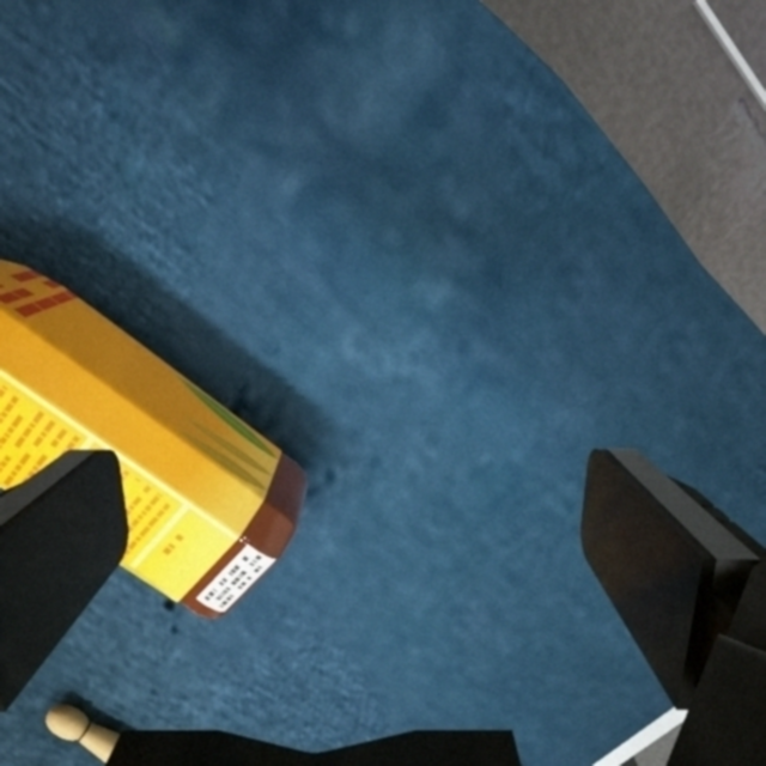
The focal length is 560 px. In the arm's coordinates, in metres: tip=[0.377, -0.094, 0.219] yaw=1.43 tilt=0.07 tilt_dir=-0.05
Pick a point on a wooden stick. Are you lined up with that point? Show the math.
Wooden stick: at (71, 729)
Where the gripper would land: (369, 318)
Offset right in the image ≈ -0.161 m
Offset up in the image ≈ -0.222 m
Image right, in the arm's axes = (cos(yaw), sin(yaw)) = (cos(1.43), sin(1.43)) = (0.140, 0.990)
Image up, in the arm's axes = (-sin(yaw), cos(yaw)) = (-0.990, 0.140)
Move = offset right × image right + offset up × image up = -0.161 × (0.140, 0.990) + (-0.222) × (-0.990, 0.140) = (0.197, -0.190) m
Target = tip + move = (0.377, -0.094) + (0.197, -0.190) = (0.574, -0.284) m
Distance to move = √(0.197² + (-0.190)²) = 0.274 m
Lined up (within 0.02 m)? 0.274 ≥ 0.02, so no
